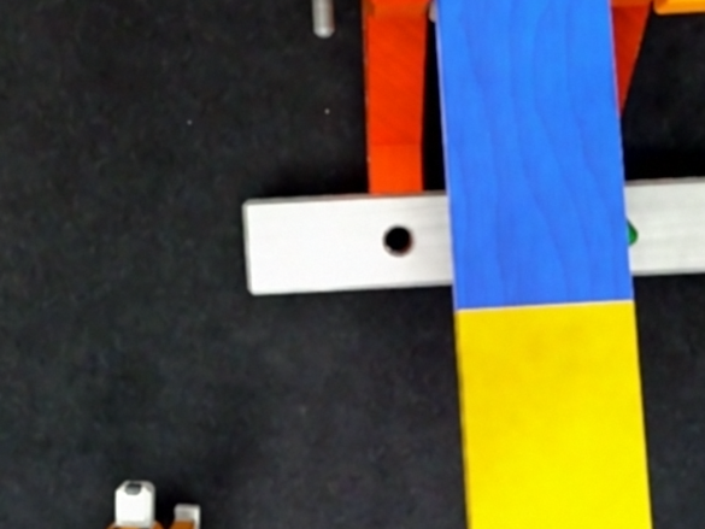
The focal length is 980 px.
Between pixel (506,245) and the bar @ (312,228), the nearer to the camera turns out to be pixel (506,245).
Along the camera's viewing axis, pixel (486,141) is 14.8 cm out.
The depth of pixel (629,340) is 14.3 cm.
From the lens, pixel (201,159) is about 19.9 cm away.
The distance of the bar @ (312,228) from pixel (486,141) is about 5.1 cm.
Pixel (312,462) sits 20.4 cm from the camera.
